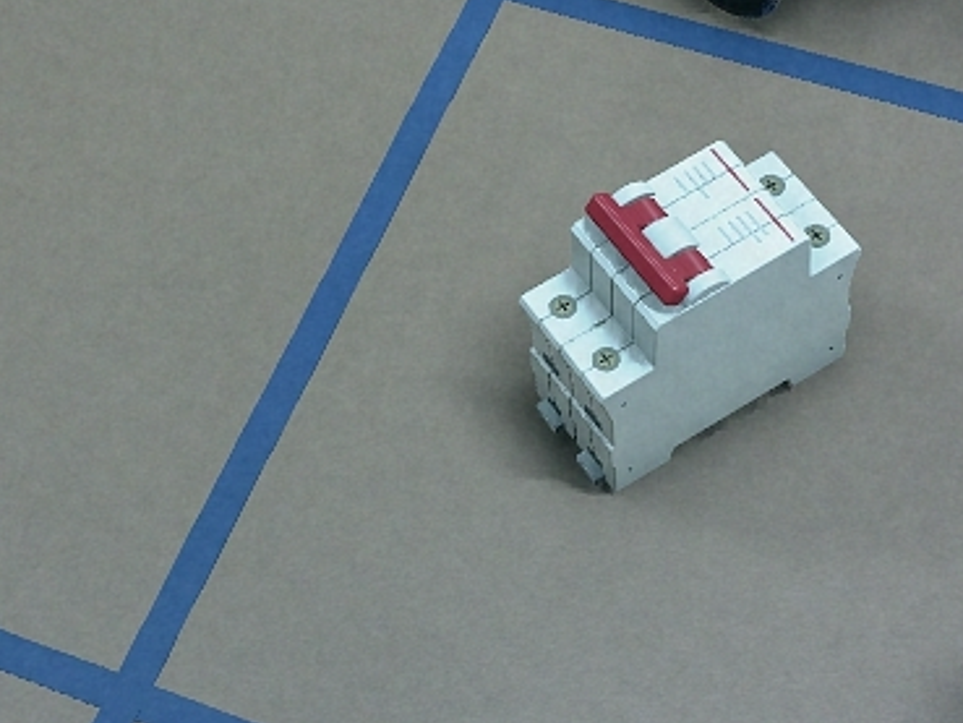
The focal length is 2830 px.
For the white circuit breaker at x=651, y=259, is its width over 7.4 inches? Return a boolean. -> False
